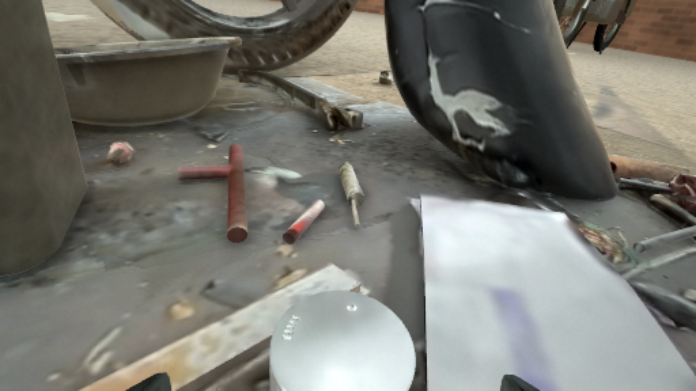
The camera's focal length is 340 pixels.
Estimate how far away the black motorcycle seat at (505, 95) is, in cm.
35.3
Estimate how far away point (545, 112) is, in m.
0.337
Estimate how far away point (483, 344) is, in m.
0.182
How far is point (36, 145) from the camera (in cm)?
18.3
